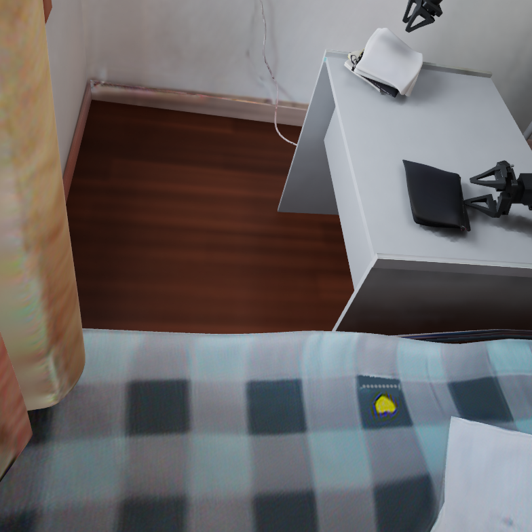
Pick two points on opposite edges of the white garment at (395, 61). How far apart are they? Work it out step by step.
True size ≈ 17.5 cm
Edge pixels: (365, 47), (418, 72)
Apparent size = sqrt((418 - 365)^2 + (72 - 47)^2) = 59 px
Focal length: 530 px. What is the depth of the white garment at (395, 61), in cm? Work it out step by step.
Distance = focal length * true size / apparent size = 530 * 17.5 / 59 = 157.2 cm
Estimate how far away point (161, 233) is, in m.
2.01
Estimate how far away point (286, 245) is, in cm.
211.4
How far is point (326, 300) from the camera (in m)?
1.99
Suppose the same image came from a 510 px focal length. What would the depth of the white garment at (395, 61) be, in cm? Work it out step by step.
Distance = focal length * true size / apparent size = 510 * 17.5 / 59 = 151.3 cm
